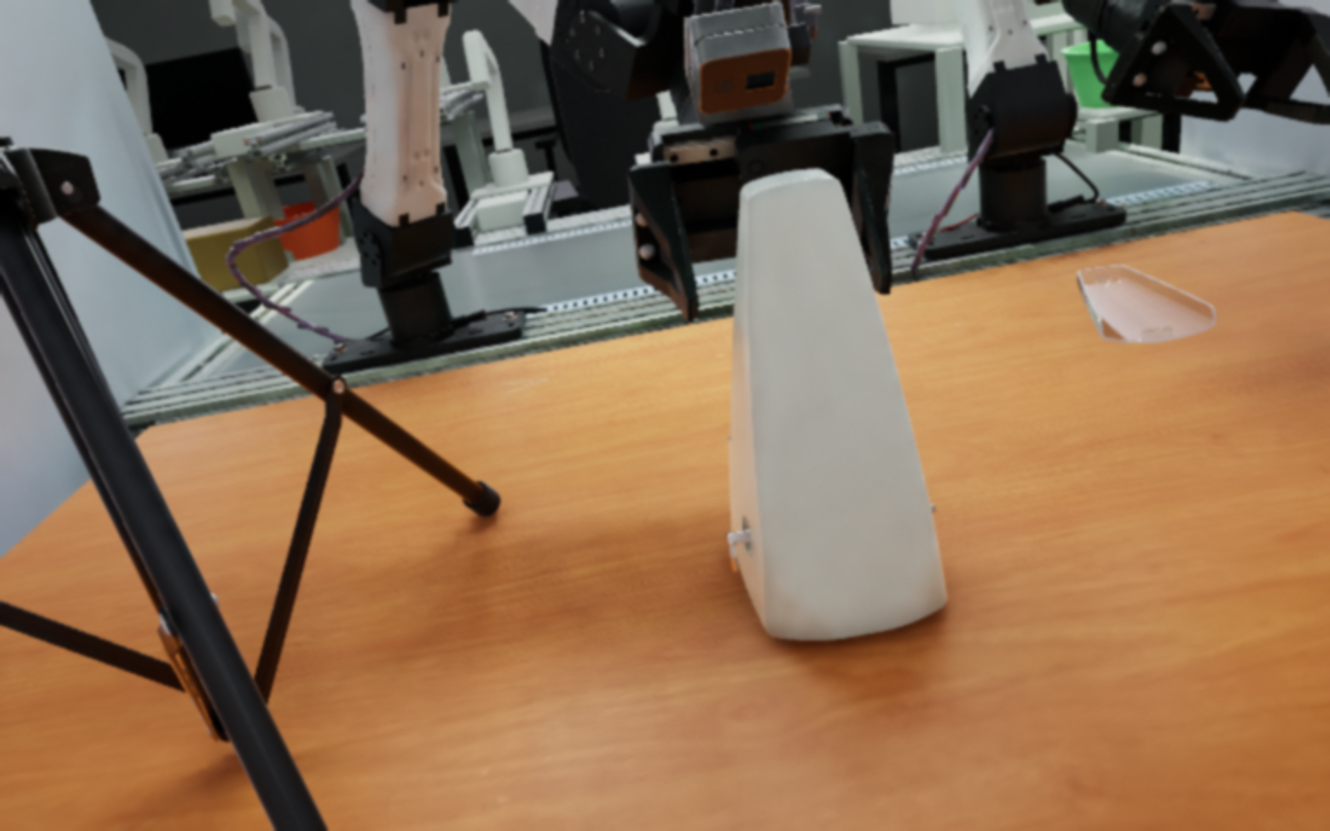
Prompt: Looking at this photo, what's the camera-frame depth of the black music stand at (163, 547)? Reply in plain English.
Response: The distance from the camera to the black music stand at (163, 547) is 27.6 centimetres.

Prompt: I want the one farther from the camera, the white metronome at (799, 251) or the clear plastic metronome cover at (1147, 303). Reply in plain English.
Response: Depth comparison of the white metronome at (799, 251) and the clear plastic metronome cover at (1147, 303): the farther is the clear plastic metronome cover.

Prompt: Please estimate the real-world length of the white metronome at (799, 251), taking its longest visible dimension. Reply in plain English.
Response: Measured end to end, the white metronome at (799, 251) is approximately 20.2 centimetres.

